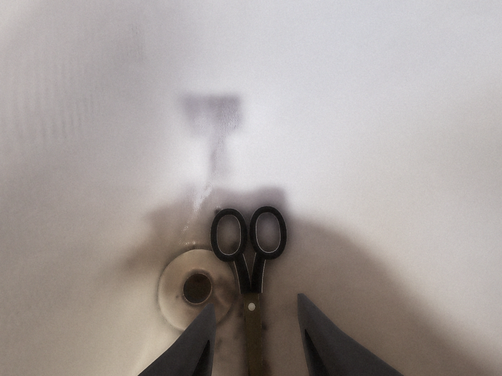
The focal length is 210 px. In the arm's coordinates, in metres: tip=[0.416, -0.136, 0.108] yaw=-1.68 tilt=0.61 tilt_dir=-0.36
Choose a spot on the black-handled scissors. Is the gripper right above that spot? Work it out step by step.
Black-handled scissors: pixel (260, 258)
Where the gripper would land: (244, 293)
Gap right in the picture: about 0.013 m
Gap up in the picture: about 0.024 m
Picture right, in the arm's axes = (cos(yaw), sin(yaw)) = (cos(-1.68), sin(-1.68)) = (-0.109, -0.994)
Picture up, in the arm's axes = (-sin(yaw), cos(yaw)) = (0.994, -0.109)
Move = gap right * picture right + gap up * picture up = 0.013 * (-0.109, -0.994) + 0.024 * (0.994, -0.109) = (0.022, -0.016) m
Goal = tip + move = (0.416, -0.136) + (0.022, -0.016) = (0.438, -0.152) m
Length of the move = sqrt(0.022^2 + (-0.016)^2) = 0.027 m
Lined up (within 0.02 m)? 0.027 >= 0.02, so no
